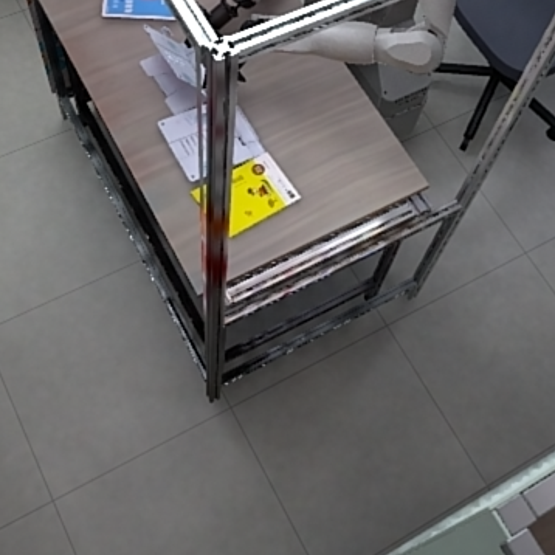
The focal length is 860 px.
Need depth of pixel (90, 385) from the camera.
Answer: 281 cm
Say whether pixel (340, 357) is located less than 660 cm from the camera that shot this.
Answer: yep
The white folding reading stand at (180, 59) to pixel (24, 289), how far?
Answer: 104 cm
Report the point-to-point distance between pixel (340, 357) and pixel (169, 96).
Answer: 107 cm
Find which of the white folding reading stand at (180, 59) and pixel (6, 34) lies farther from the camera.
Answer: pixel (6, 34)
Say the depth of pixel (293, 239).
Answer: 223 cm
